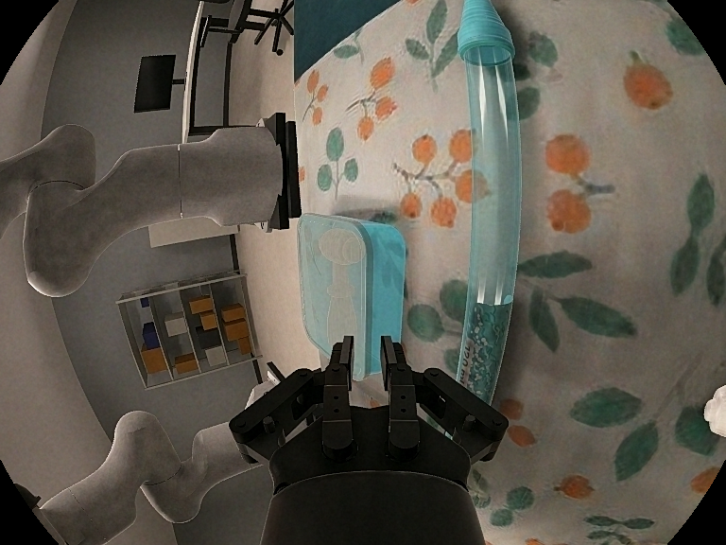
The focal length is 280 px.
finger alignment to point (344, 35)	left 22 millimeters, then up 279 millimeters
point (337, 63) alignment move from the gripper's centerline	left 29 millimeters, then up 246 millimeters
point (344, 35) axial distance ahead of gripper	111 millimeters
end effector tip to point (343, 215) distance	140 millimeters
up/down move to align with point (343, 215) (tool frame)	up 84 millimeters
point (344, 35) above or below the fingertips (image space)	above
